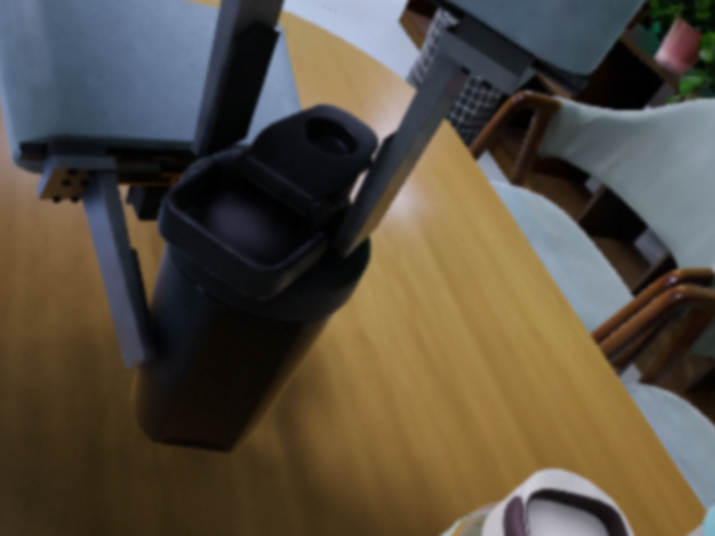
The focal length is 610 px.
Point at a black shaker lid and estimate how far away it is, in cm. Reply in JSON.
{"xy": [257, 215], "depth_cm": 23.8}
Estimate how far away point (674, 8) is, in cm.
175.8
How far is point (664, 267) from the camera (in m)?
1.814
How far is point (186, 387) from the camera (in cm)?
28.7
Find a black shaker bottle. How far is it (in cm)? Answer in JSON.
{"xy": [215, 375], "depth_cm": 28.4}
